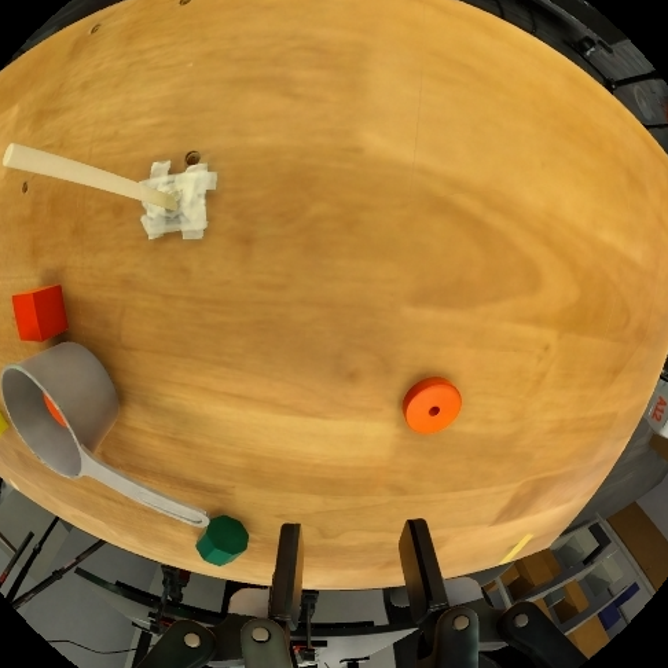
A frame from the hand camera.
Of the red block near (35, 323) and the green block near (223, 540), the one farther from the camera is the green block.
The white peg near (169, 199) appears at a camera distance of twelve centimetres.
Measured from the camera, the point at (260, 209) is thirteen centimetres away.
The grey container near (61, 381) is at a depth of eleven centimetres.
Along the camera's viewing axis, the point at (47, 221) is twelve centimetres out.
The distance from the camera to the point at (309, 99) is eleven centimetres.
